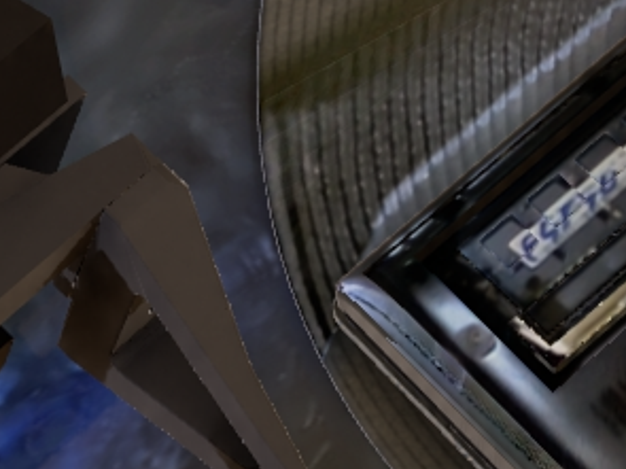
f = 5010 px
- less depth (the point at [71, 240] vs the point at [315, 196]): the point at [71, 240]
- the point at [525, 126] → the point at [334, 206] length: 6 cm
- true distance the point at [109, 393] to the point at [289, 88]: 10 cm
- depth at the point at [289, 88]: 132 cm
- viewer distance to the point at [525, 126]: 129 cm
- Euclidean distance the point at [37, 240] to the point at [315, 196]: 26 cm
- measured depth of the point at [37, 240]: 106 cm
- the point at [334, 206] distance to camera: 131 cm
